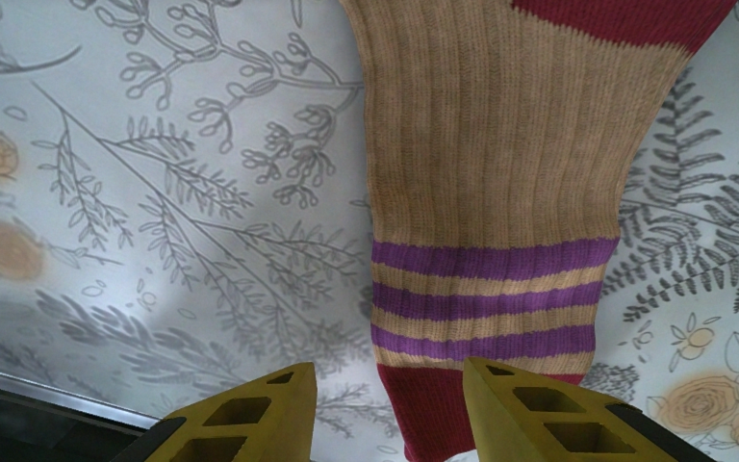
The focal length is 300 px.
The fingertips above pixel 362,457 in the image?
Yes.
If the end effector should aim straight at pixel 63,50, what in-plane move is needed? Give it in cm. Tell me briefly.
10.5 centimeters left and 9.5 centimeters up, then it's aligned.
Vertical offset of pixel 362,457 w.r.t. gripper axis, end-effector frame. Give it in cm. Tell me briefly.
Estimate: 9.8 centimeters down.
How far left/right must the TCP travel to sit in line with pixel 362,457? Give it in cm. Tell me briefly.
Close to 1.0 centimeters left.
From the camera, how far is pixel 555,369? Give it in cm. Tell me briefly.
I'd estimate 12.0 centimeters.
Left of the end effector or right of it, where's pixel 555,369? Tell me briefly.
right
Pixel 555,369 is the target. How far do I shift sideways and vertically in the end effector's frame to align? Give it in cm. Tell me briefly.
Go 6.9 centimeters right and 2.0 centimeters down.
